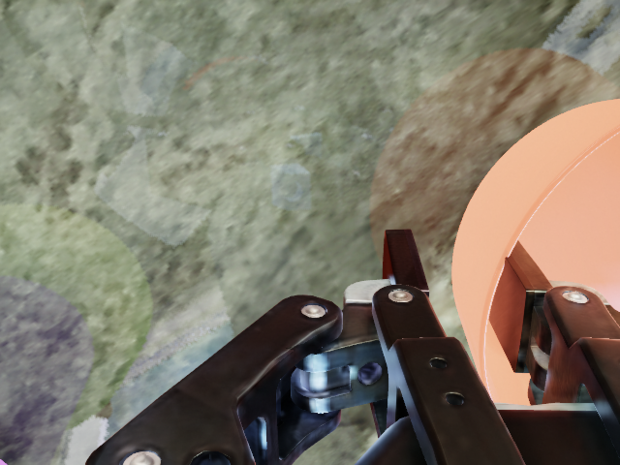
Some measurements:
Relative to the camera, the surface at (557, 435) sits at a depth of 9.1cm.
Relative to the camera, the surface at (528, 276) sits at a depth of 13.9cm.
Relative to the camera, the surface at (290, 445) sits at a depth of 11.8cm.
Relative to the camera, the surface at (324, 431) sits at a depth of 12.5cm.
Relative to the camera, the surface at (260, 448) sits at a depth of 10.8cm.
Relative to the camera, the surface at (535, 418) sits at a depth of 9.4cm.
